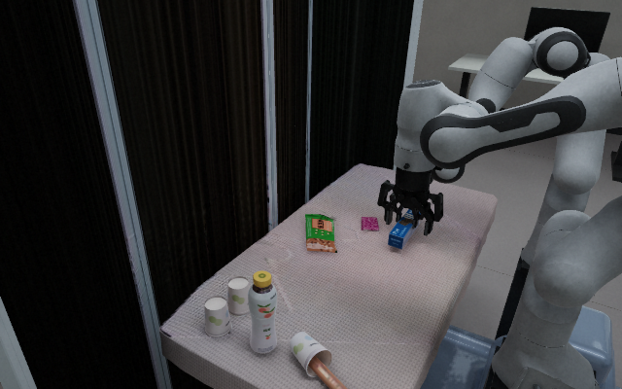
Order the green snack bag at 320,230 and the white bottle at 261,304 by distance to the camera: which is closest?
Answer: white bottle
Not the pixel distance, the real one: how far is the white paper cup at 304,347 from the blue cracker box at 402,229 in meters? Leave out the unit.
Answer: 0.588
I'm checking: the white paper cup at 304,347 further than 0.8 m from the camera?
Answer: Yes
How far off is pixel 42,37 from whoever took this picture in meters? Leave out the unit.
Answer: 0.784
Is pixel 209,315 in excess of 0.5 m from the lens?
Answer: Yes
Which is closer: pixel 568,268, the blue cracker box at 402,229?
Answer: pixel 568,268
